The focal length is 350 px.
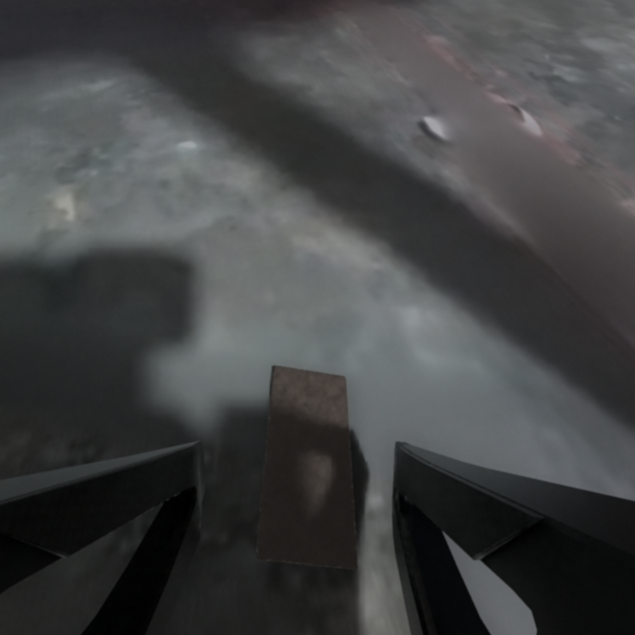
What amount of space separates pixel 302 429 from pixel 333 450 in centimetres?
1.2

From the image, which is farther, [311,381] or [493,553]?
[311,381]

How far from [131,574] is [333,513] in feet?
0.171

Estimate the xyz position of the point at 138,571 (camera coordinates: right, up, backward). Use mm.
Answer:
(-35, -51, -68)

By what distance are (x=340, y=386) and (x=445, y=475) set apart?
69mm

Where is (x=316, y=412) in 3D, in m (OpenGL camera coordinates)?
(0.000, -0.032, -0.115)

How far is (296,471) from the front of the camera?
105mm

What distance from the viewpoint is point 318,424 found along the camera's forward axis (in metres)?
0.112

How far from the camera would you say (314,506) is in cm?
10.0

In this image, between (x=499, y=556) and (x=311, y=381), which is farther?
(x=311, y=381)

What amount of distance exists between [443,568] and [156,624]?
0.055 metres

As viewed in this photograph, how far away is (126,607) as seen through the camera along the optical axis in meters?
0.062

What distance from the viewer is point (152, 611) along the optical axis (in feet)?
0.203

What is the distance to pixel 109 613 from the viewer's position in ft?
0.202

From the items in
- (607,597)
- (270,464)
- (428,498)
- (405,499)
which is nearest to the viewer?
(607,597)

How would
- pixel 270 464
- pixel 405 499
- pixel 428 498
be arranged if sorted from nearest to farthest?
pixel 428 498
pixel 405 499
pixel 270 464

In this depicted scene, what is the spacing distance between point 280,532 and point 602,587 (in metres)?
0.088

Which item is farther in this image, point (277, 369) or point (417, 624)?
point (277, 369)

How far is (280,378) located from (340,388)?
21 mm

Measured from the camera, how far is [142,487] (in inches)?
2.36

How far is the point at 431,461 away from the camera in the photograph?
64 mm

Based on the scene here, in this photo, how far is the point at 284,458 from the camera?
107 mm

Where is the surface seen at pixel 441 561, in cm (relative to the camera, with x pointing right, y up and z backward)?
(2.5, -4.9, -6.8)
